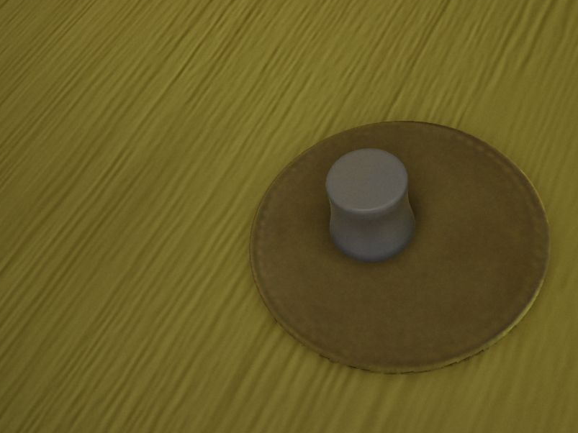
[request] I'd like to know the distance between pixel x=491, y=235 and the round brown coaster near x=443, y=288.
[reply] About 1.0 in.
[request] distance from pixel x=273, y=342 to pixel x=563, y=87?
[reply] About 5.7 in.
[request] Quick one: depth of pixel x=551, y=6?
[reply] About 11.3 in.
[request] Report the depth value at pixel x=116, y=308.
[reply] About 9.4 in.
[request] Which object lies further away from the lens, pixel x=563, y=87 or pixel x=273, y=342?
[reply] Pixel x=563, y=87.
